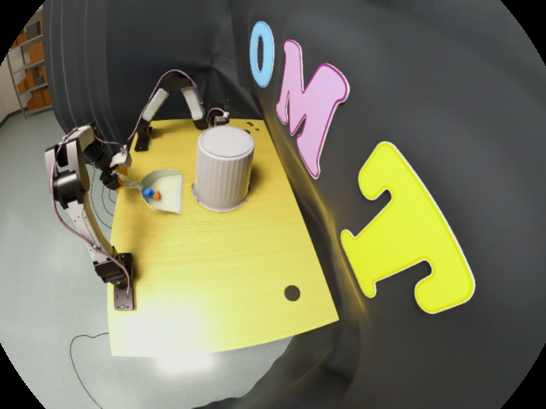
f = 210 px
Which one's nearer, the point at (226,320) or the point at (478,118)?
point at (478,118)
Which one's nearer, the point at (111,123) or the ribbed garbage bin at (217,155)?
ribbed garbage bin at (217,155)
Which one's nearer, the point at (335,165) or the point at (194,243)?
point at (335,165)
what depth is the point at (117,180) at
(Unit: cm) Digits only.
57.4
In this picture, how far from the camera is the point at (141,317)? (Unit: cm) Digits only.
50.6
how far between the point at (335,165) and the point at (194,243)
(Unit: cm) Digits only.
54.2
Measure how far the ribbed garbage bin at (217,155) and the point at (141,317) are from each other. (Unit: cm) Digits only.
57.5
